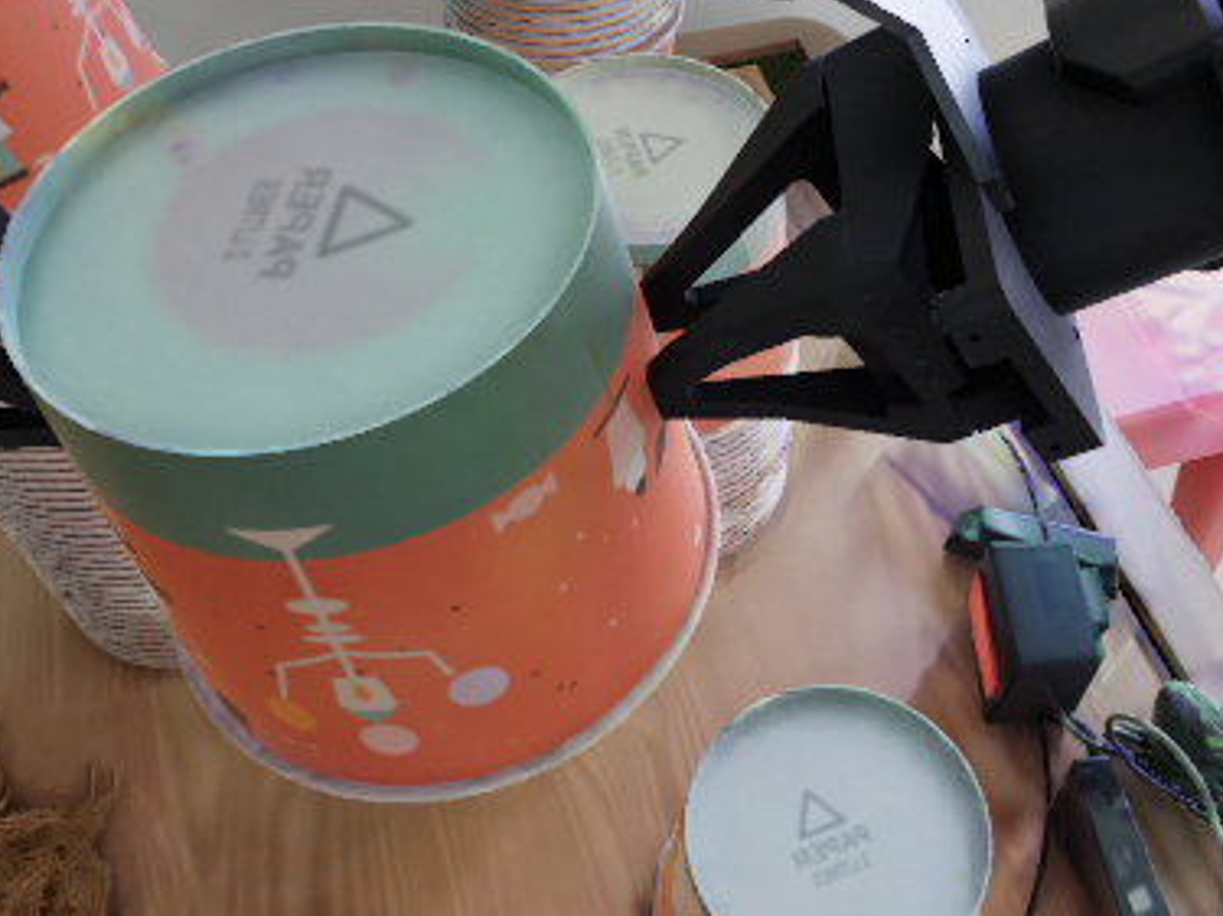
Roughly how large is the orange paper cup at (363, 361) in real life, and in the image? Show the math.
Real size ~ 19.9 cm
Edge pixels: (198, 59), (577, 752)
Size in pixels = sqrt((577 - 198)**2 + (752 - 59)**2) = 790 px
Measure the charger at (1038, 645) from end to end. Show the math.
Real size ~ 9.3 cm
Edge pixels: (1038, 541), (1038, 713)
Size in pixels = 713 - 541 = 172 px
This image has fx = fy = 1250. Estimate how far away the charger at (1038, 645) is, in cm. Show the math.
Distance from the camera = focal length * real size / size in pixels = 1250 * 9.3 / 172 = 67.6 cm
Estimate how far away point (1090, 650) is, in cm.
65.0
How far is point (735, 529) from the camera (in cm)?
73.5
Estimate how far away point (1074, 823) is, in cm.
64.4
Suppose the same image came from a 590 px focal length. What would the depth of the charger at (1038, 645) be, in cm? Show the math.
Distance from the camera = focal length * real size / size in pixels = 590 * 9.3 / 172 = 31.9 cm
